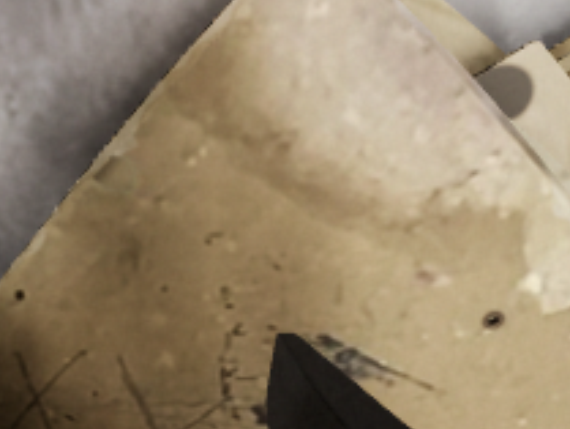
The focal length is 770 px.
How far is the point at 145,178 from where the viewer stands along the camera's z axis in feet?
0.514

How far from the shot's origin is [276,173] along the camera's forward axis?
0.161m

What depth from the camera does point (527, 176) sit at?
171mm

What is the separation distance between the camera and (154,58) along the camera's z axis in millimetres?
168

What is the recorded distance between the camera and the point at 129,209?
6.27 inches

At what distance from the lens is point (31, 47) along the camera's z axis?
0.528 feet

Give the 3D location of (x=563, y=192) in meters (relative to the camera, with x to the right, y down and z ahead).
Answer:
(0.054, -0.004, 0.174)

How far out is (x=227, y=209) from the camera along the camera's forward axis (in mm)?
163

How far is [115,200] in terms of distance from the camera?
0.518ft

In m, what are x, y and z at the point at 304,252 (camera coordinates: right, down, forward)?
(0.003, 0.008, 0.171)

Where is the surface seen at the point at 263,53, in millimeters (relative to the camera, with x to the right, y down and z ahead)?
(-5, -30, 149)

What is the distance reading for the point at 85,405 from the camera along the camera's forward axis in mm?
181
